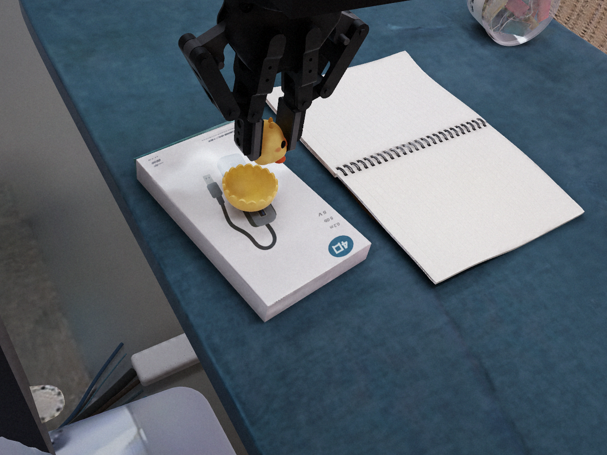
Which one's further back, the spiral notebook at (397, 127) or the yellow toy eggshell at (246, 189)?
spiral notebook
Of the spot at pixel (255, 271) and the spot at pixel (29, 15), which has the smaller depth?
spot at pixel (255, 271)
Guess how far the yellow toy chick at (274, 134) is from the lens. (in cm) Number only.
42.8
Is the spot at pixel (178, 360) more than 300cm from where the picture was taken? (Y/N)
N
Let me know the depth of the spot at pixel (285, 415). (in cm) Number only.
39.2
